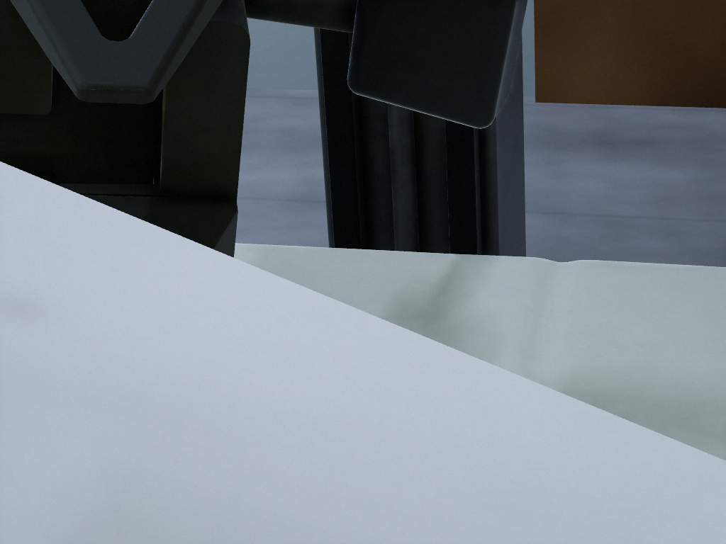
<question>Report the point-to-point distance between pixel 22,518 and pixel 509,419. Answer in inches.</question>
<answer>3.5</answer>
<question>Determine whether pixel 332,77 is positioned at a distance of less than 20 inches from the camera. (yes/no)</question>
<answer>no</answer>
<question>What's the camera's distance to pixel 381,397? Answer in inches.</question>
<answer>10.4</answer>
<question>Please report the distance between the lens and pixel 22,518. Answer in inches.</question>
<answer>8.4</answer>
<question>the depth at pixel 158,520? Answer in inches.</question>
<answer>8.7</answer>
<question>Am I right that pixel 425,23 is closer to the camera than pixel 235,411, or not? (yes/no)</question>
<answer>no</answer>
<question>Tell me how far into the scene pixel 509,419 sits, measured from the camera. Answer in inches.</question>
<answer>10.6</answer>
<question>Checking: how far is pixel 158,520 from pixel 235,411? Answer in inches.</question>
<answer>1.2</answer>
